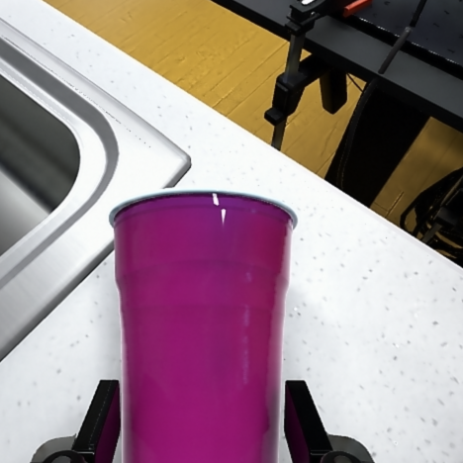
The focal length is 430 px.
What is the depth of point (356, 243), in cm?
25.6
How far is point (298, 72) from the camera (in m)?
0.445
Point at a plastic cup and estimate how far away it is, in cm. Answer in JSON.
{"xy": [230, 276], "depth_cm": 16.5}
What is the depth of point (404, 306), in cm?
23.7
